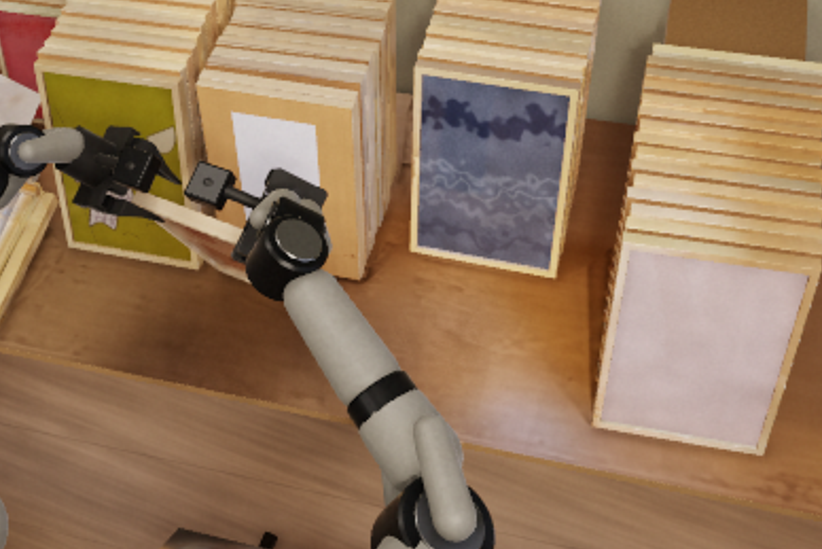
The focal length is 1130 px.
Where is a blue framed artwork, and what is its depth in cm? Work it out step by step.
Pixel: (501, 174)
Endpoints: (413, 159), (569, 179)
Size in pixels = sqrt((569 - 413)^2 + (179 - 159)^2) = 157 px
Actual size ≈ 20.7 cm
Depth = focal length * actual size / size in pixels = 1130 * 20.7 / 157 = 149.0 cm
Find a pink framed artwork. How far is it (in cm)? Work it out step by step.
Pixel: (691, 302)
Endpoints: (608, 326), (793, 357)
Size in pixels = sqrt((793 - 608)^2 + (357 - 326)^2) = 188 px
Actual size ≈ 20.7 cm
Depth = focal length * actual size / size in pixels = 1130 * 20.7 / 188 = 124.4 cm
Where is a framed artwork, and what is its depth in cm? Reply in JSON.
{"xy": [257, 81], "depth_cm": 143.3}
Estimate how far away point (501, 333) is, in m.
1.523
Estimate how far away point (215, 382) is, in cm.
151.9
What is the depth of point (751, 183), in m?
1.271
